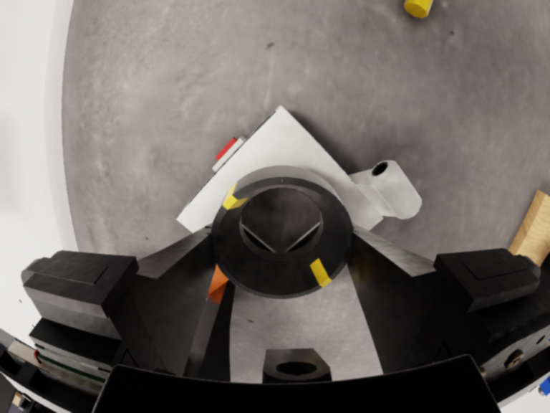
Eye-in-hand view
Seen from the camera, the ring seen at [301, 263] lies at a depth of 0.13 metres.
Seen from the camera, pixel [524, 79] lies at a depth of 0.12 metres.
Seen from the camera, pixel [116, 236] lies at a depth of 0.18 metres.
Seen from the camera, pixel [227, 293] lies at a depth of 0.15 metres.
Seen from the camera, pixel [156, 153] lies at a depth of 0.15 metres.
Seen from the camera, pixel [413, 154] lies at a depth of 0.15 metres.
